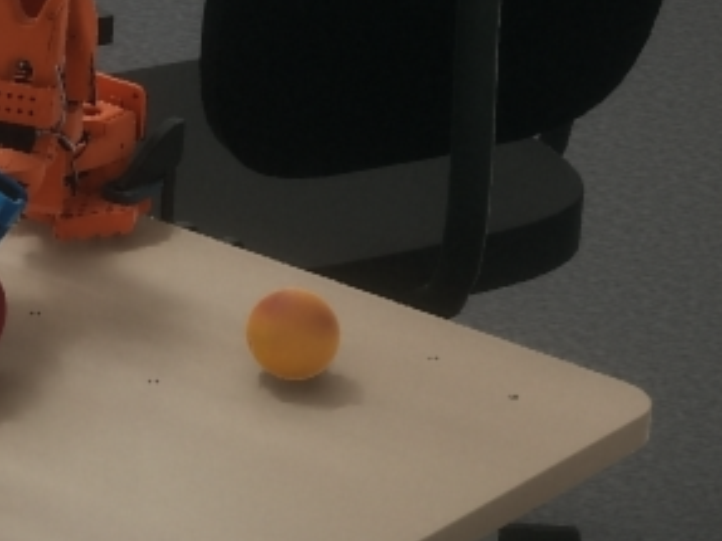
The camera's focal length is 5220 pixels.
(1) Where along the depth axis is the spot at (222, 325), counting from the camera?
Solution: 3.6 meters
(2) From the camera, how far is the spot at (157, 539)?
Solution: 3.3 meters
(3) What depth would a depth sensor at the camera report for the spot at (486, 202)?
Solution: 4.3 meters
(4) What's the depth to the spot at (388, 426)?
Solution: 3.5 meters
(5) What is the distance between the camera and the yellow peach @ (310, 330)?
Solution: 3.5 meters
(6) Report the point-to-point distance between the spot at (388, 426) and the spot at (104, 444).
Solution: 0.2 meters
